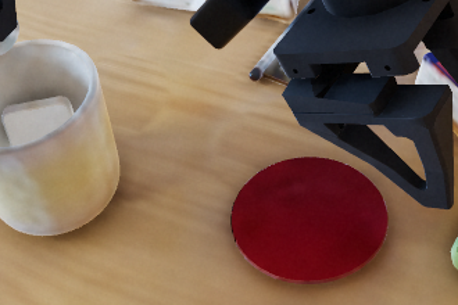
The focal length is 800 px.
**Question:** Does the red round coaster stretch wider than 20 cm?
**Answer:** No.

